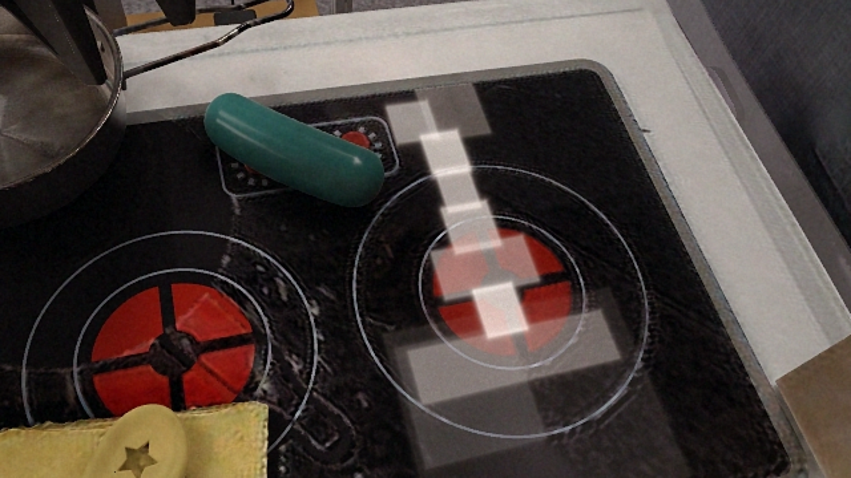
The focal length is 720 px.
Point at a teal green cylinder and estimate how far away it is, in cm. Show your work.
Location: (282, 159)
Endpoints: (204, 115), (380, 189)
Apparent size = √((380 − 204)² + (189 − 115)²) = 191 px
Physical size ≈ 6.9 cm
Depth = focal length × physical size / apparent size = 720 × 6.9 / 191 = 26.0 cm
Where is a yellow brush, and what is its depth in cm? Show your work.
Location: (111, 449)
Endpoints: (100, 440), (188, 440)
Apparent size = 188 − 100 = 88 px
Physical size ≈ 2.6 cm
Depth = focal length × physical size / apparent size = 720 × 2.6 / 88 = 21.3 cm
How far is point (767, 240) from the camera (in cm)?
28.8
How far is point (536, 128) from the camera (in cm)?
29.8
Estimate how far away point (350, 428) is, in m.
0.227
